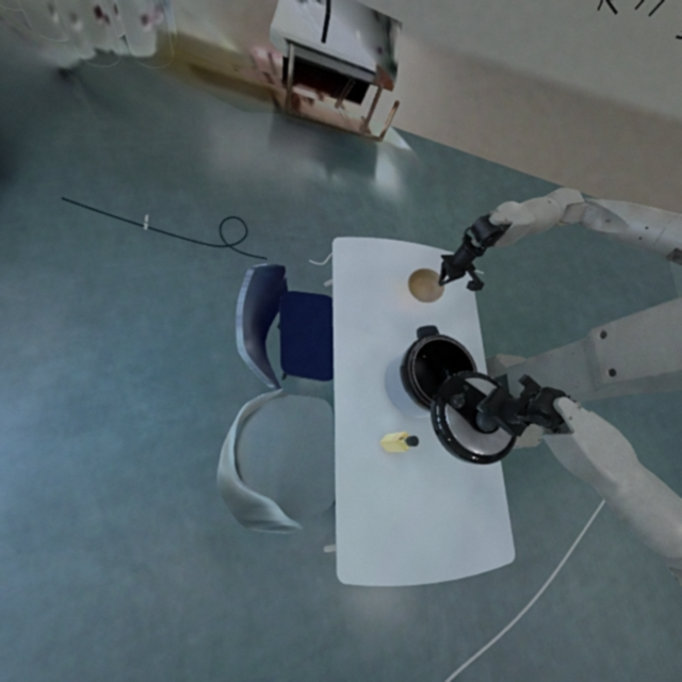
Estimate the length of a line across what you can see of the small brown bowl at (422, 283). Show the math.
Physical size: about 10.8 cm
Edges: (426, 268), (426, 302)
Apparent size = 302 - 268 = 34 px
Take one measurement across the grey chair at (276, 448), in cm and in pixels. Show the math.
Physical size: about 50.0 cm
Edges: (276, 391), (276, 532)
Apparent size = 532 - 391 = 141 px
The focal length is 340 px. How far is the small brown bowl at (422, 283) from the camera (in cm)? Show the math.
Distance from the camera = focal length * physical size / apparent size = 340 * 10.8 / 34 = 108.0 cm
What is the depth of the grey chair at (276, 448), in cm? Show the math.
Distance from the camera = focal length * physical size / apparent size = 340 * 50.0 / 141 = 120.6 cm
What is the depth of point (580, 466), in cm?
65.1
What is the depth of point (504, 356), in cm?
187.3
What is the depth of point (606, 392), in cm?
113.4
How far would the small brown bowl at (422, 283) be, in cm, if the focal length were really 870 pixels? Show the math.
Distance from the camera = focal length * physical size / apparent size = 870 * 10.8 / 34 = 276.4 cm
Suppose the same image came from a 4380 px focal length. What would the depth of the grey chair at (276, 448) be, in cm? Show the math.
Distance from the camera = focal length * physical size / apparent size = 4380 * 50.0 / 141 = 1553.2 cm
